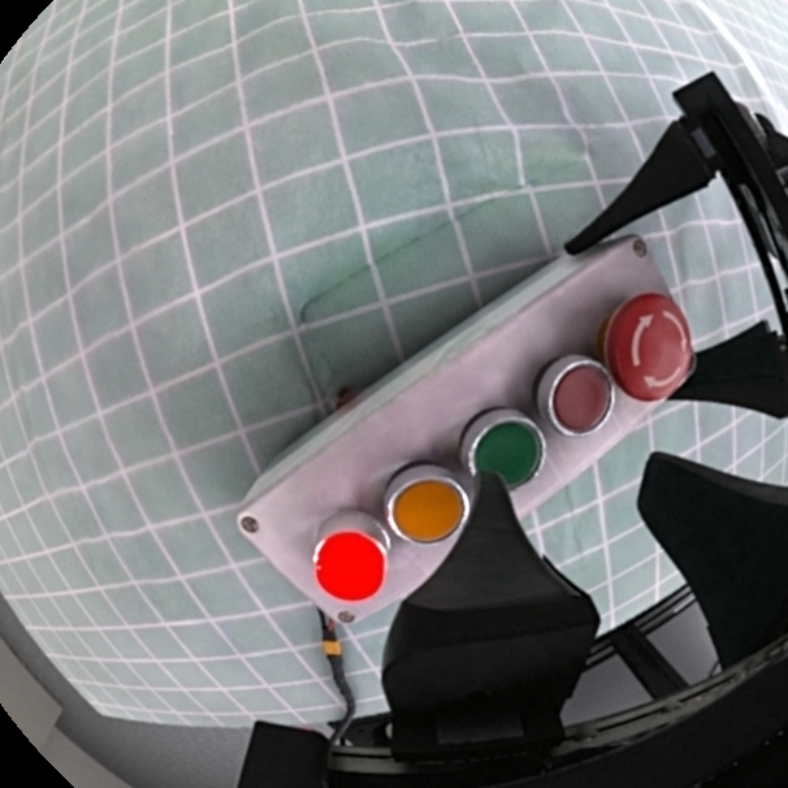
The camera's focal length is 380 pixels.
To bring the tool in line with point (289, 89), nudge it left.
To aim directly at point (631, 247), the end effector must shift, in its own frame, up.
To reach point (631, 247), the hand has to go right.
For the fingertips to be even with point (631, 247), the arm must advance 0.037 m.
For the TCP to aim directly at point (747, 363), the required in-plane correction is 0.087 m right and 0.034 m up.
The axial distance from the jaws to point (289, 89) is 0.092 m.
